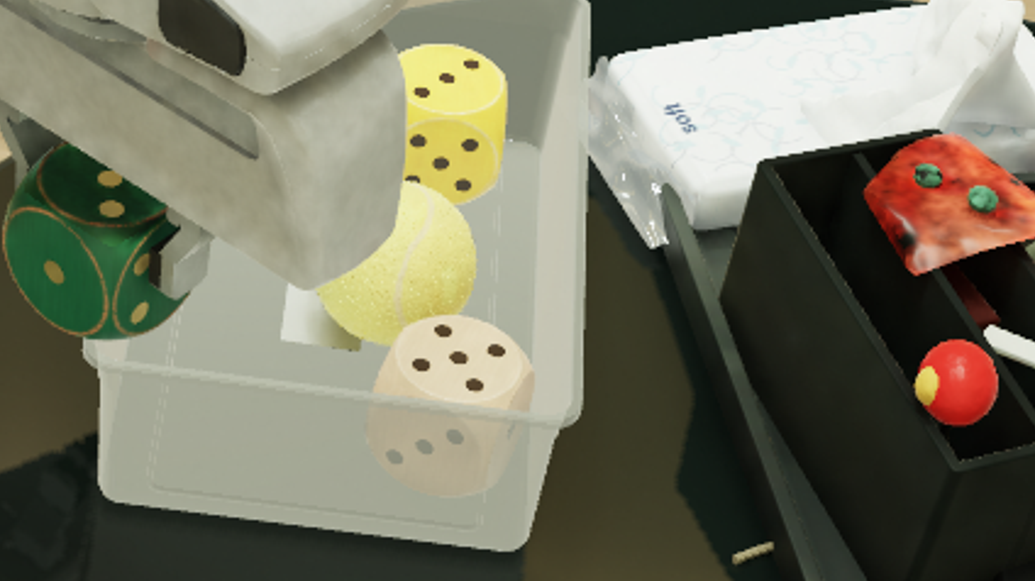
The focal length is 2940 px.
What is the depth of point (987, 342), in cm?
106.7
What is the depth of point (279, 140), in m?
0.839
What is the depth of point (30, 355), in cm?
113.4
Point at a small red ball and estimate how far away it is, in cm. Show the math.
Location: (960, 391)
Opposite edges: (935, 349), (980, 417)
Apparent size = √((980 − 935)² + (417 − 349)²) = 82 px
Physical size ≈ 2.8 cm
Distance from the camera = focal length × physical size / apparent size = 2940 × 2.8 / 82 = 100.4 cm
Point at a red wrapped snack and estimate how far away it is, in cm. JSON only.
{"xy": [972, 194], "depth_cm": 110.4}
